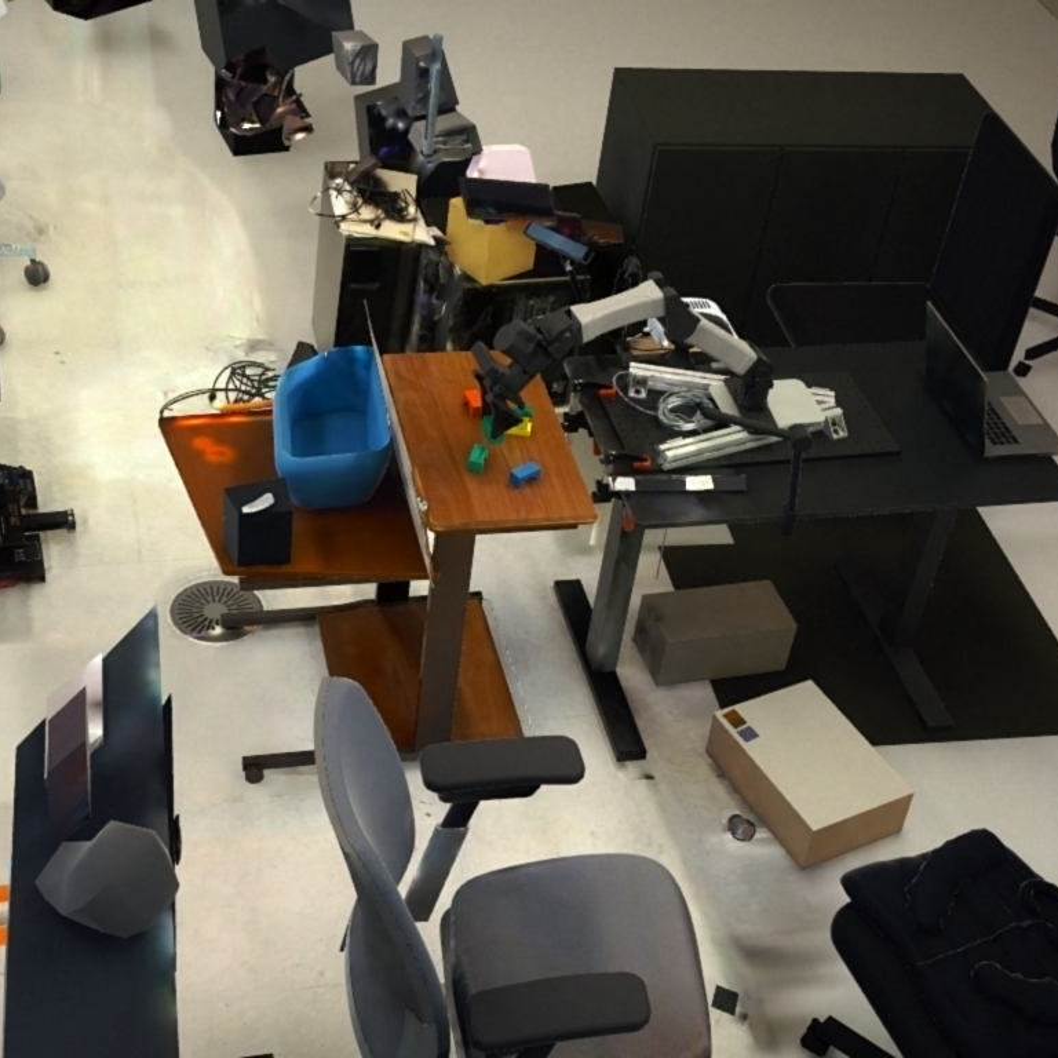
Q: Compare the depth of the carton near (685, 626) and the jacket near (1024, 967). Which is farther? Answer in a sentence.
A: The carton is farther.
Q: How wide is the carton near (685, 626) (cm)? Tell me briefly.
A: Somewhere near 22 cm.
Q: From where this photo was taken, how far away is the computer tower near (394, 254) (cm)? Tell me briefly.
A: Depth: 469 cm.
